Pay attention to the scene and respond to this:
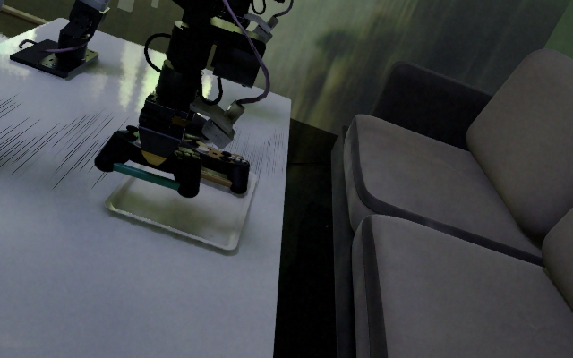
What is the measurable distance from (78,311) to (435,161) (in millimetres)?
1356

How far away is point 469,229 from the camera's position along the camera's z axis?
145.7 centimetres

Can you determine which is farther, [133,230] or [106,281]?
[133,230]

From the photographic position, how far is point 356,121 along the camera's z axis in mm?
1960

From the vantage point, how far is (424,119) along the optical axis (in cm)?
214.4

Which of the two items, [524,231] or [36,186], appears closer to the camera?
[36,186]

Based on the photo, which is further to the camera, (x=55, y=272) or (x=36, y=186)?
(x=36, y=186)

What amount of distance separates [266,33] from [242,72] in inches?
20.61

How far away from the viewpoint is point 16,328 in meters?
0.587

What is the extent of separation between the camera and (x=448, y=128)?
2.155 m

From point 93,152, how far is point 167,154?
26.7cm

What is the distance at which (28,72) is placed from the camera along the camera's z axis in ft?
3.796

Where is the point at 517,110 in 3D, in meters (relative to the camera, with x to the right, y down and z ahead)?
(0.755, -0.223, 1.771)

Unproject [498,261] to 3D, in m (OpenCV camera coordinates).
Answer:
(0.511, 0.200, 1.311)

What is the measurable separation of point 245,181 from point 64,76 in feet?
1.634

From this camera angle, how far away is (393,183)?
1.498 metres

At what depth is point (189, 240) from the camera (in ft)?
2.740

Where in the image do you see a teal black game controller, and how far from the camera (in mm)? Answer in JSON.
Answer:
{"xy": [187, 166], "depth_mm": 806}
